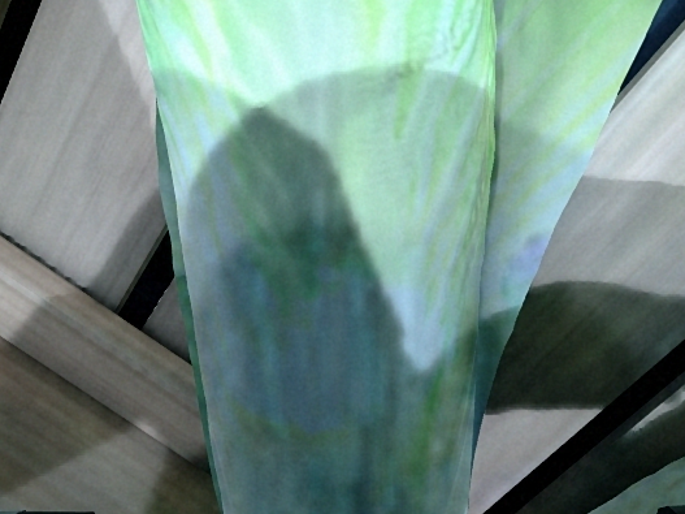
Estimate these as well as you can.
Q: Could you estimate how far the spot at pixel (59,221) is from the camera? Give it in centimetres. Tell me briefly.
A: About 19.6 centimeters.
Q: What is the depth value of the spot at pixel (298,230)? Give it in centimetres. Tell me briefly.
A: 10.0 centimeters or so.
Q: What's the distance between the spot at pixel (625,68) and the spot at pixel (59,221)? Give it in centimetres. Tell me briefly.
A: Looks like 17.4 centimeters.
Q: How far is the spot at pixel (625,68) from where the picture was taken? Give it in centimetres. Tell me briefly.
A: Maybe 9.5 centimeters.
